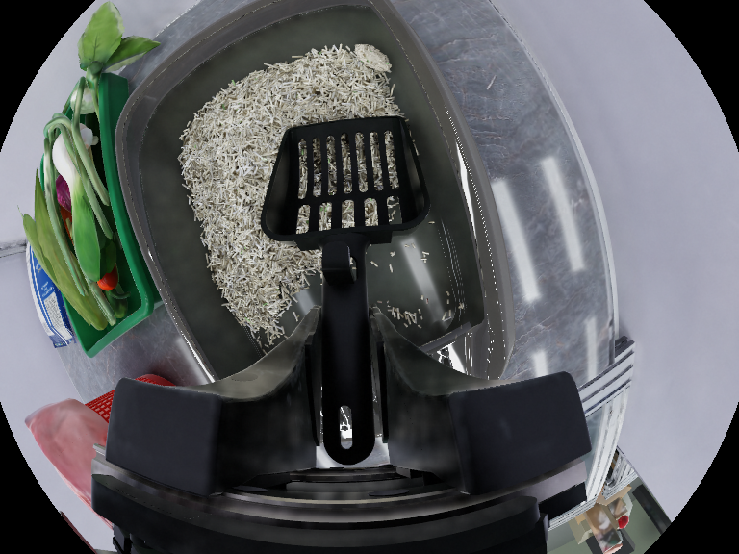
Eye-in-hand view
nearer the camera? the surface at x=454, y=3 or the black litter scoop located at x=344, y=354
That's the black litter scoop located at x=344, y=354.
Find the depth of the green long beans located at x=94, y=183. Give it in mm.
Maybe 162 mm.
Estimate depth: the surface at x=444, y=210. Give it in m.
Depth: 0.224 m.
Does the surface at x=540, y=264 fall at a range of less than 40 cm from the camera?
Yes
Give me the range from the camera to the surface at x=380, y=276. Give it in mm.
Close to 243 mm.
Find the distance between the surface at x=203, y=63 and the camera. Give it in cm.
Approximately 14.7 cm.
